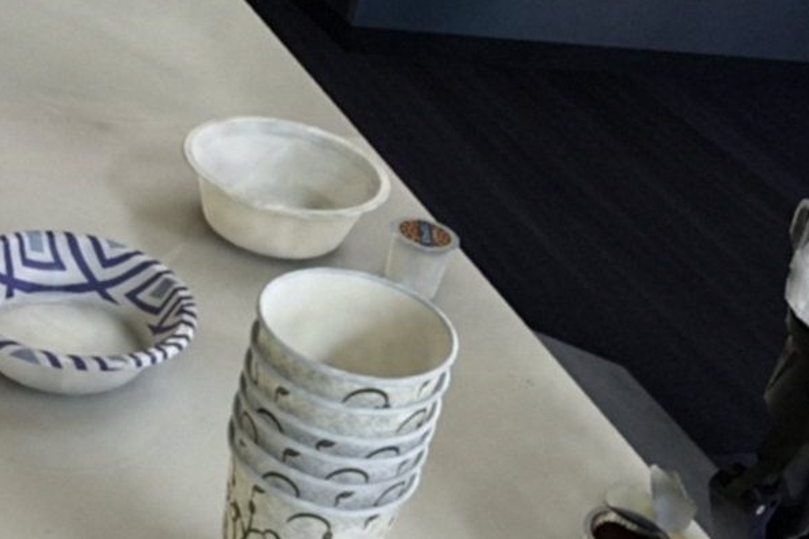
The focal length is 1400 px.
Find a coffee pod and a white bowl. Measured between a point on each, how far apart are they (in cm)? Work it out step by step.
Coffee pod: pixel (418, 264), depth ~ 98.6 cm
White bowl: pixel (256, 169), depth ~ 109.3 cm
Difference across the image ~ 13.9 cm
Depth difference = 109.3 - 98.6 = 10.7 cm
Straight-line distance = sqrt(difference across the image**2 + depth difference**2) = sqrt(13.9**2 + 10.7**2) = 17.5 cm
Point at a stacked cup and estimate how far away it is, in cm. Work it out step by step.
Pixel: (351, 321)
Edge pixels: (257, 314), (452, 363)
Size in the image = sqrt((452 - 257)**2 + (363 - 314)**2) = 201 px
Actual size ~ 8.4 cm
Depth = focal length * actual size / size in the image = 1400 * 8.4 / 201 = 58.5 cm
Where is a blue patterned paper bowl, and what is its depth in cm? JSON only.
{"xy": [33, 317], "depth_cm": 86.8}
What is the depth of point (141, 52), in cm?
130.9
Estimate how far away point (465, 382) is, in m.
0.921
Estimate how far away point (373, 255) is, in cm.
105.2
